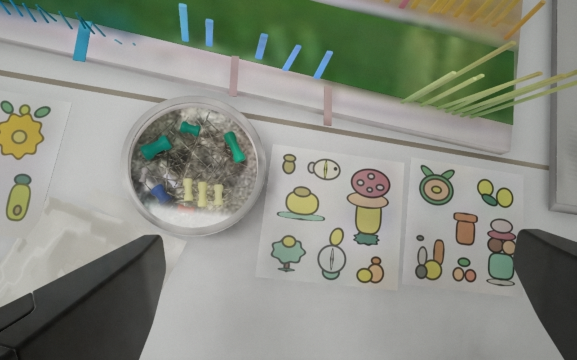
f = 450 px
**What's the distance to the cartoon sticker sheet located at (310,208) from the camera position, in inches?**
Roughly 9.0 inches from the viewpoint.

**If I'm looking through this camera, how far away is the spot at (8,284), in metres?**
About 0.199 metres.

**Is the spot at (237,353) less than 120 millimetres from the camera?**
No.

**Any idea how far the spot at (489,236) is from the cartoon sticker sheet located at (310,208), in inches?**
About 4.0 inches, straight-line.

